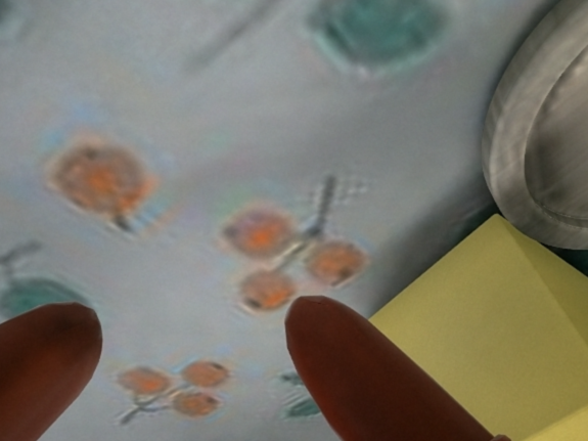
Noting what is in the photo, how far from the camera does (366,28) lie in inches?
5.02

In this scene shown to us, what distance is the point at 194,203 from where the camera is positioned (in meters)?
0.16

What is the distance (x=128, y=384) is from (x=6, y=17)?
6.10 inches

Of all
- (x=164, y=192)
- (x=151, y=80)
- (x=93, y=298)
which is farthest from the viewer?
(x=93, y=298)

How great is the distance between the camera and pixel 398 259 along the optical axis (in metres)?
0.18

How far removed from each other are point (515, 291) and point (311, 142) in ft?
0.26

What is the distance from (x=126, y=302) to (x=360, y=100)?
0.11 metres

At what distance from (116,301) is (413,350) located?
0.11 meters

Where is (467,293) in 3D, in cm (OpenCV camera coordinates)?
(5.9, 2.5, 17.1)

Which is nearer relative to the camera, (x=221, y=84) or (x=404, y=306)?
(x=221, y=84)

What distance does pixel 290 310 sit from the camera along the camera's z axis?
3.16 inches

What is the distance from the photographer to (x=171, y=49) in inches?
4.91

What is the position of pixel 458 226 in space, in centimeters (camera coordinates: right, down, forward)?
(5.8, 0.2, 17.8)

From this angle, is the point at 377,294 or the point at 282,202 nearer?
the point at 282,202

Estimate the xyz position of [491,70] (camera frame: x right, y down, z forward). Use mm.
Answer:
(55, -42, 140)

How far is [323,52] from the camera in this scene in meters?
0.13

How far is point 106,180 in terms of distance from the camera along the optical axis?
0.484ft

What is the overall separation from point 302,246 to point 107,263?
2.62 inches

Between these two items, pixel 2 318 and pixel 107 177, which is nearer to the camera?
pixel 107 177

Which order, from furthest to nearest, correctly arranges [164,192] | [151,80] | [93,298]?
[93,298], [164,192], [151,80]

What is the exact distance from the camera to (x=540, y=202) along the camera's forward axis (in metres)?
0.17

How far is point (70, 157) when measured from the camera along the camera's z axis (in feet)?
0.46
